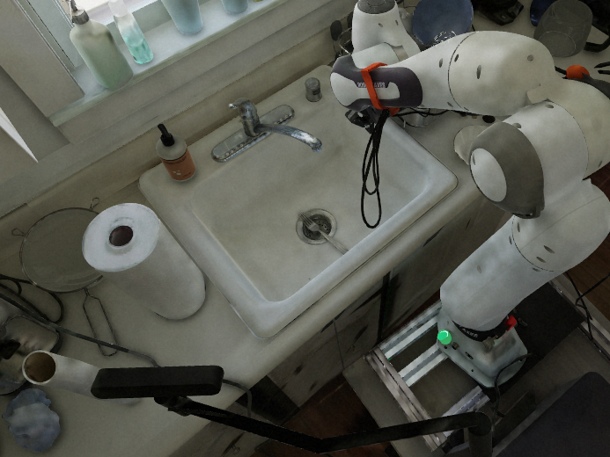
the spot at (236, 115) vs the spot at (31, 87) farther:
the spot at (236, 115)
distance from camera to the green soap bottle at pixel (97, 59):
100.7 cm
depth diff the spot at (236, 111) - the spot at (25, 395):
34.2 cm
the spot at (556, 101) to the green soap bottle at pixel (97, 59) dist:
86.4 cm
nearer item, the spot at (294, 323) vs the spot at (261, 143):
the spot at (294, 323)
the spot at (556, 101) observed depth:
52.4 cm
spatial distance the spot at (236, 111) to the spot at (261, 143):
13.3 cm
